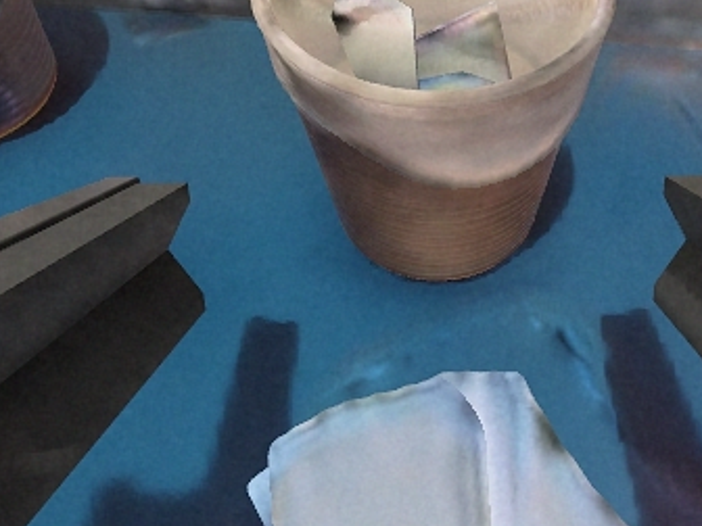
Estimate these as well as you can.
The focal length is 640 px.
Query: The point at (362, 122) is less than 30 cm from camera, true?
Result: Yes.
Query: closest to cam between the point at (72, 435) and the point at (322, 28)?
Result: The point at (72, 435).
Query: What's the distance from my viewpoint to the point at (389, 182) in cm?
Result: 12.8 cm.
